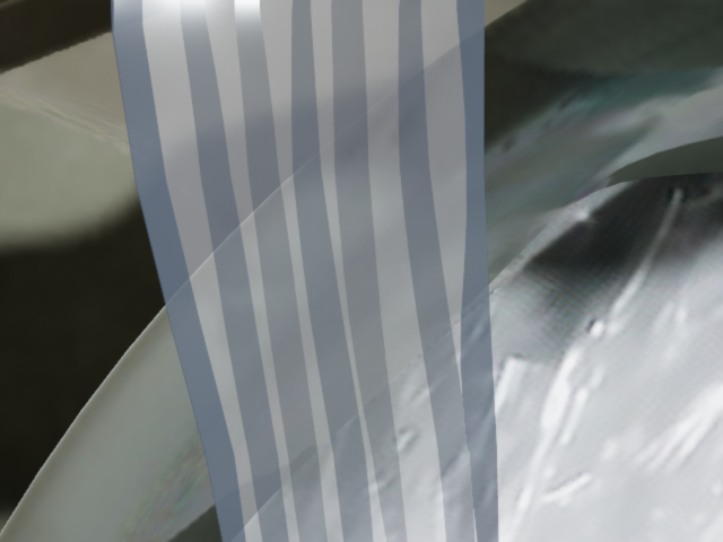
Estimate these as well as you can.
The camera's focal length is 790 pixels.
the surface at 653,320 range from camera: 19.3 cm
the surface at 611,53 range from camera: 15.0 cm
the surface at 642,102 range from camera: 17.5 cm
the surface at 577,378 range from camera: 19.4 cm
the surface at 662,203 range from camera: 19.0 cm
the surface at 589,503 range from camera: 19.6 cm
the surface at 623,541 depth estimate: 19.5 cm
3D dist the surface at 589,503 to the surface at 642,102: 9.8 cm
